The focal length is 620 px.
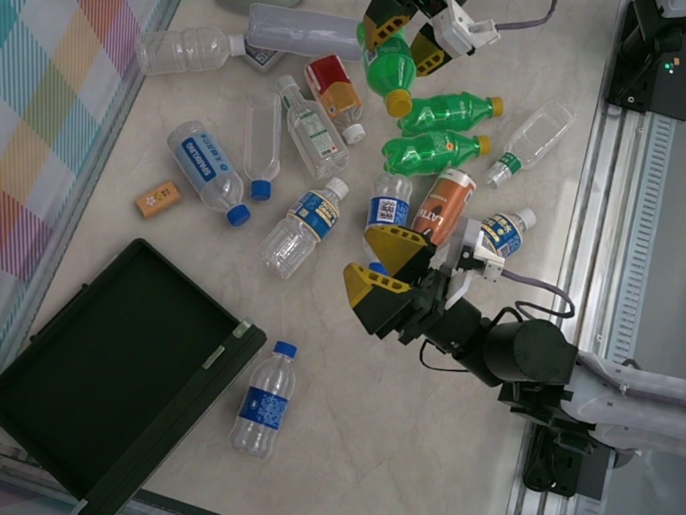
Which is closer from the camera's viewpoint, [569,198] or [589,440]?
[589,440]

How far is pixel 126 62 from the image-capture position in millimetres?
987

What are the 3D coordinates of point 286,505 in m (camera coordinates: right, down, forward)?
(-0.075, 0.330, 0.819)

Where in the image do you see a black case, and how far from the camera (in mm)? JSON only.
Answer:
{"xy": [128, 379], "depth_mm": 847}

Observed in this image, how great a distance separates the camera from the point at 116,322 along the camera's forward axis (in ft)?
2.84

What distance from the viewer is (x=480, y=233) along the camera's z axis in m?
0.61

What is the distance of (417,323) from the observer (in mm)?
597

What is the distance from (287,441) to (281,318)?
0.17 metres

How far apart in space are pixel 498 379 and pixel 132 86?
2.505ft

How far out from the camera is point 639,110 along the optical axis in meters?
0.99

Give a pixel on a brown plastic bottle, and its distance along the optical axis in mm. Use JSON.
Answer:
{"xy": [457, 189], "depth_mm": 885}

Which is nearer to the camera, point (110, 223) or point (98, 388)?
point (98, 388)

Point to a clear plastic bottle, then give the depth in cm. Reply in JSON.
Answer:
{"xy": [538, 137], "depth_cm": 92.0}

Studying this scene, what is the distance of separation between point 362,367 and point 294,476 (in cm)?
17.2

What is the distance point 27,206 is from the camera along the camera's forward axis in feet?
2.75

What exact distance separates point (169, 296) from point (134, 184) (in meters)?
0.18

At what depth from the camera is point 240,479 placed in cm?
82.5

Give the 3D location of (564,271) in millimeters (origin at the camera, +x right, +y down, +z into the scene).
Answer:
(333, 22, 926)

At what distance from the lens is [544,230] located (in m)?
0.94

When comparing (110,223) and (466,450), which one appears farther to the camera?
(110,223)
